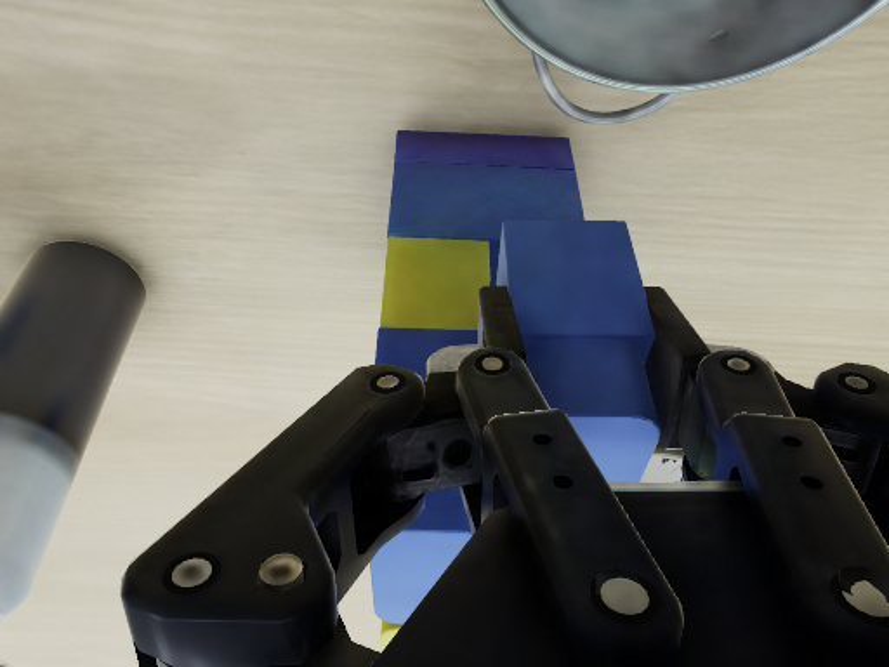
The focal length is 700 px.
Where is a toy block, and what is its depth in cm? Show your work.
Position in the image: (502, 155)
Opposite edges: (396, 145), (572, 154)
Span in the image = √((572 - 396)² + (154 - 145)²) = 176 px
True span ≈ 6.2 cm
Depth = focal length × true span / span in the image = 700 × 6.2 / 176 = 24.7 cm
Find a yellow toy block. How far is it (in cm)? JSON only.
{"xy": [414, 264], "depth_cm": 20.7}
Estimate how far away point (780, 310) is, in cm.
32.3
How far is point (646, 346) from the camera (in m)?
0.15
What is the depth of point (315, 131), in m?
0.25
